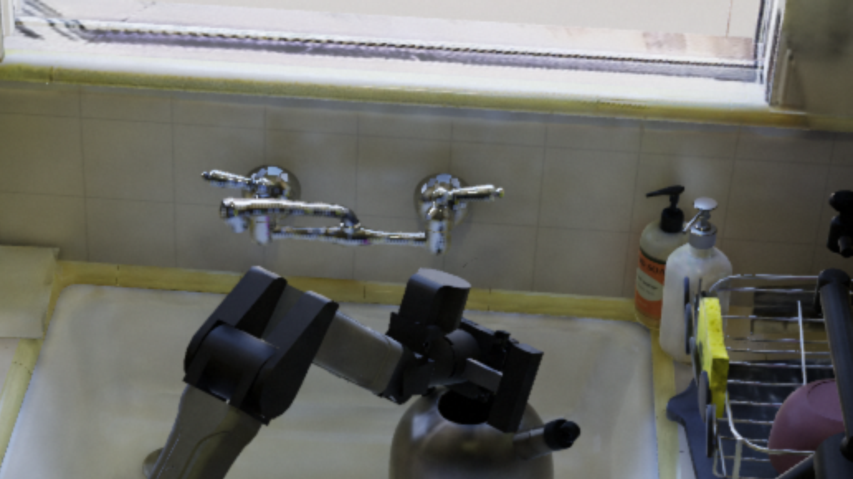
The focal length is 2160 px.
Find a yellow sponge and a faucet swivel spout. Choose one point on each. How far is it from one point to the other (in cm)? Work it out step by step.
Yellow sponge: at (708, 355), depth ≈ 224.4 cm
Faucet swivel spout: at (240, 218), depth ≈ 238.5 cm
Gap across the image ≈ 51.4 cm
Depth gap = 238.5 − 224.4 = 14.1 cm
Total distance = √(gap across the image² + depth gap²) = √(51.4² + 14.1²) = 53.3 cm
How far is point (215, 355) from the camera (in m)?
1.942
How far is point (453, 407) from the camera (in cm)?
256.6
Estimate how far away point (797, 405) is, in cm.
222.8
